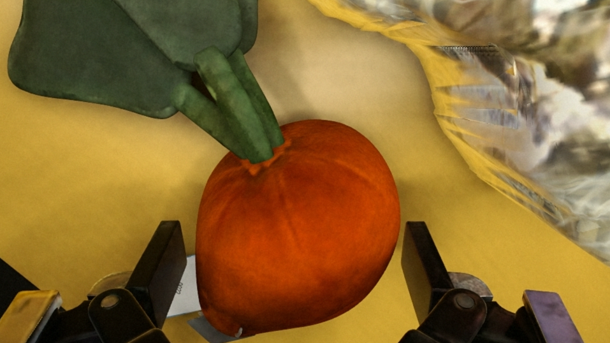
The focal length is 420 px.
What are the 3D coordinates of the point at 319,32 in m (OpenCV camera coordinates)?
(0.006, -0.060, 0.180)

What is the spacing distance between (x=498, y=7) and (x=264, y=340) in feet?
0.631

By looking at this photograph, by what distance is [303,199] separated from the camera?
5.24 inches

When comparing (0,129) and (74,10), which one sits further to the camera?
(0,129)

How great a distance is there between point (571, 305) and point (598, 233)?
13.2 cm

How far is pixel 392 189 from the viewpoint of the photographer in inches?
5.95

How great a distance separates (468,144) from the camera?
0.167 meters

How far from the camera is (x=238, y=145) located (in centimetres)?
15.1

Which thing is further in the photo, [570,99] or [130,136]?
[130,136]

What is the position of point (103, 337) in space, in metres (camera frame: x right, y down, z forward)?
(-0.052, 0.043, 0.109)

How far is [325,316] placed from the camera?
0.148 m

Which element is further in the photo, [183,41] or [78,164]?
[78,164]

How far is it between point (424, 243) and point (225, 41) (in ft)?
0.318

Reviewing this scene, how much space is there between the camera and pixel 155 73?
0.510 feet

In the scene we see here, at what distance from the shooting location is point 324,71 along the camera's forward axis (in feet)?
0.608

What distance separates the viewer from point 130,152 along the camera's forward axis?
19.1 cm

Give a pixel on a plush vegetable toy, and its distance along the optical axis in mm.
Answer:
[284,208], 132 mm

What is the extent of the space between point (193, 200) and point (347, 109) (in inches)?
3.30
